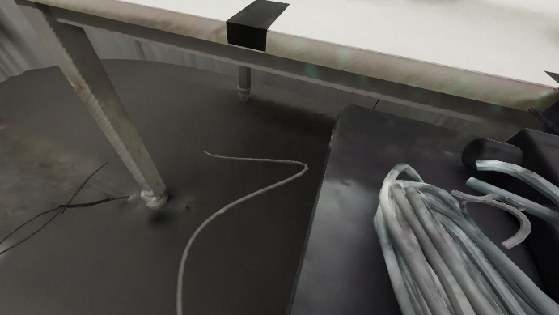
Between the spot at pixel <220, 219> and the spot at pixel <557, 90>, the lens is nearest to the spot at pixel <557, 90>.
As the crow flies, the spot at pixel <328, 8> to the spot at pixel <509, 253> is 32.4 cm.
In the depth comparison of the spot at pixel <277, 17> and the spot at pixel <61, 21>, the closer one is the spot at pixel <277, 17>.
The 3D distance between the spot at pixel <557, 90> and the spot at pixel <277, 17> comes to 27.6 cm.
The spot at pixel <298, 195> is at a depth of 100.0 cm.
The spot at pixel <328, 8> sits 30.6 cm from the camera.
